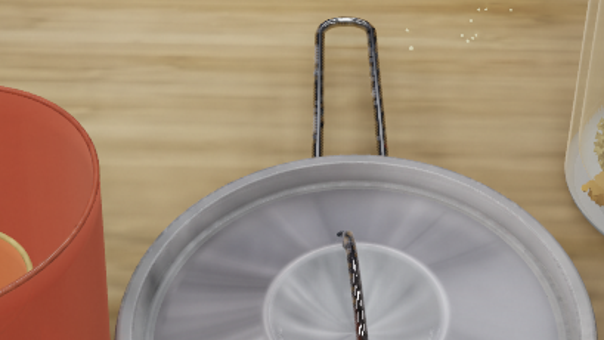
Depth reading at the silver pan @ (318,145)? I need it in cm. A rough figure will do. Somewhere near 34 cm.
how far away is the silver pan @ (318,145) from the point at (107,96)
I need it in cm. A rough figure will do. The distance is about 9 cm.
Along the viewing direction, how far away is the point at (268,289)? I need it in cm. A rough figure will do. The camera is 29 cm from the point at (268,289).
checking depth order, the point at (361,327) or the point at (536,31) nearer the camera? I'd say the point at (361,327).
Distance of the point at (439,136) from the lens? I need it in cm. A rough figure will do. 38 cm or so.
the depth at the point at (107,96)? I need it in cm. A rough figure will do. It's 40 cm away.
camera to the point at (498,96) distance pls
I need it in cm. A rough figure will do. 39 cm or so.
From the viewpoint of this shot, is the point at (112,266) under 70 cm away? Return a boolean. true
